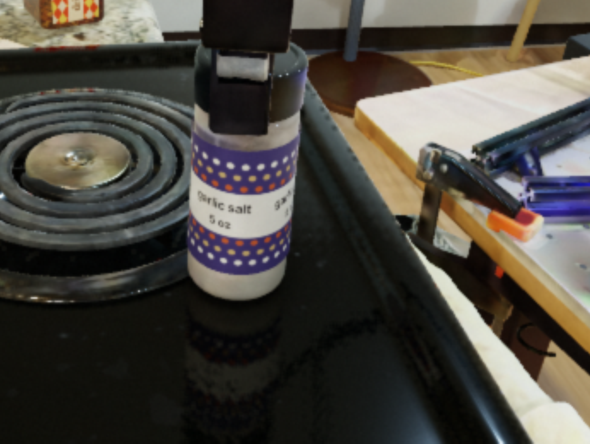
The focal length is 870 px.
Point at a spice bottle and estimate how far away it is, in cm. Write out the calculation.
Pixel: (246, 263)
Endpoints: (189, 200), (291, 207)
Span in the image = sqrt((291 - 189)^2 + (207 - 200)^2) = 102 px
Real span ≈ 4.3 cm
Distance = focal length * real span / span in the image = 870 * 4.3 / 102 = 36.7 cm
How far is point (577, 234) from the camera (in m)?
0.71
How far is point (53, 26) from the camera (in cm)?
71.9
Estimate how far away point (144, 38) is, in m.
0.73
